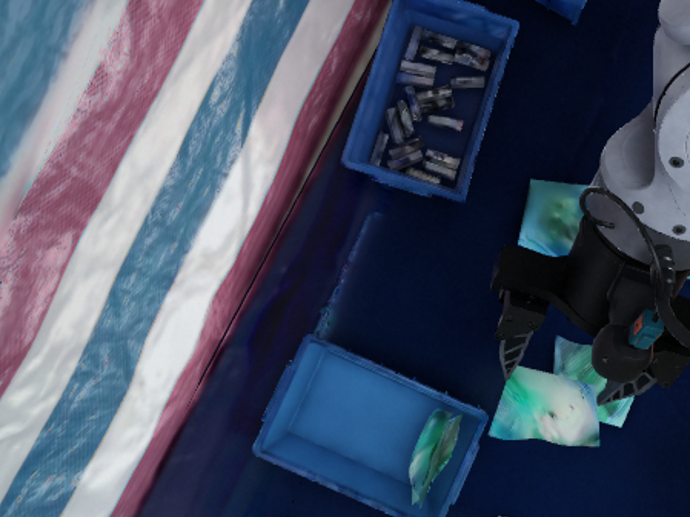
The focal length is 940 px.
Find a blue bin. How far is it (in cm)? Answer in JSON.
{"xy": [480, 31], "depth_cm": 73.9}
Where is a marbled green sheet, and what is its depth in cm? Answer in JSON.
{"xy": [530, 408], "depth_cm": 61.3}
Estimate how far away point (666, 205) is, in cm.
46.2
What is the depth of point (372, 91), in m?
0.72
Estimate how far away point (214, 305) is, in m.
0.70
